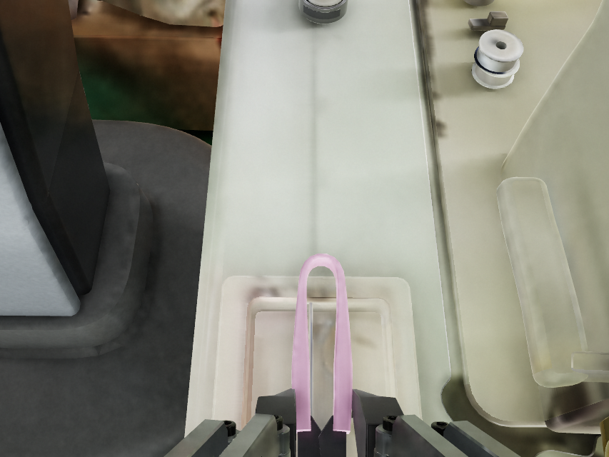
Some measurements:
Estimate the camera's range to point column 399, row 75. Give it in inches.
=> The camera is separated from point column 399, row 75 by 13.5 in.
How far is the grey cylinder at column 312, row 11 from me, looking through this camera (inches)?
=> The distance from the camera to the grey cylinder at column 312, row 11 is 13.9 in.
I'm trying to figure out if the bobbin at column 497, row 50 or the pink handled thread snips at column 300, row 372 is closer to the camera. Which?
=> Of the pink handled thread snips at column 300, row 372 and the bobbin at column 497, row 50, the one nearer the lens is the pink handled thread snips.
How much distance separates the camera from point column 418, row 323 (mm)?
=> In camera coordinates, point column 418, row 323 has a depth of 270 mm.
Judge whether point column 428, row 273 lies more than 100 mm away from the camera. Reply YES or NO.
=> YES.
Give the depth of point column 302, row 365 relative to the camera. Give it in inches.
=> Point column 302, row 365 appears at a camera distance of 8.8 in.
